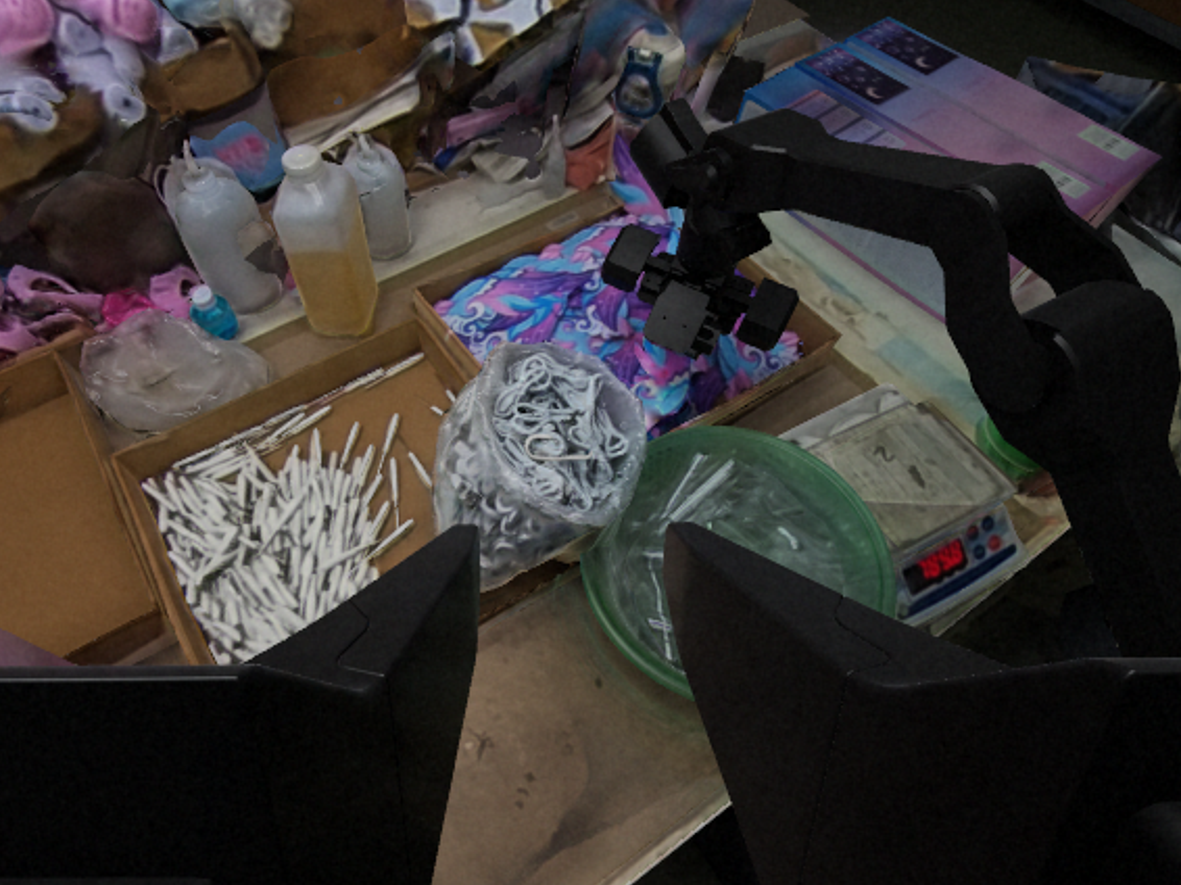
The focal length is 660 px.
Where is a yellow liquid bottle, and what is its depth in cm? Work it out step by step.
Position in the image: (336, 249)
Endpoints: (307, 183), (361, 331)
Span in pixels = sqrt((361 - 307)^2 + (331 - 183)^2) = 158 px
True span ≈ 18.5 cm
Depth = focal length * true span / span in pixels = 660 * 18.5 / 158 = 77.3 cm
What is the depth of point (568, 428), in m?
0.549
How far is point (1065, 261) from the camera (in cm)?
36.0
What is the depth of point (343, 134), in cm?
81.7
